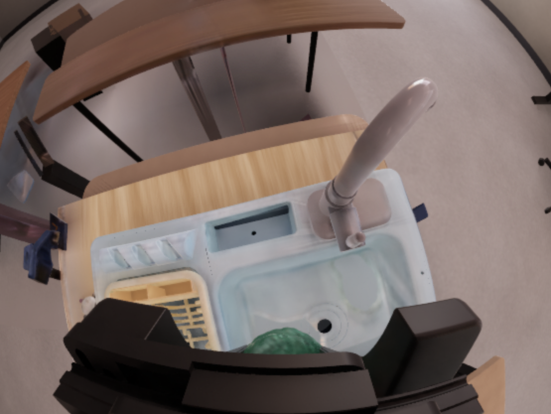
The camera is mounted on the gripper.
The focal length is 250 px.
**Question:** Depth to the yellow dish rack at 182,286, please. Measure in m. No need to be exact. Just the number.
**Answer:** 0.28

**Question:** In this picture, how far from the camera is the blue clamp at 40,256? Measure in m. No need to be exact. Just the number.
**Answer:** 0.28

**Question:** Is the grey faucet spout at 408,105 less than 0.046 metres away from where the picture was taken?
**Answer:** No.

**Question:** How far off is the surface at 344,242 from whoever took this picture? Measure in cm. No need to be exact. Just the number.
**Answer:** 21

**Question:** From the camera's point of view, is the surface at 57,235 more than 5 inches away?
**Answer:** Yes.

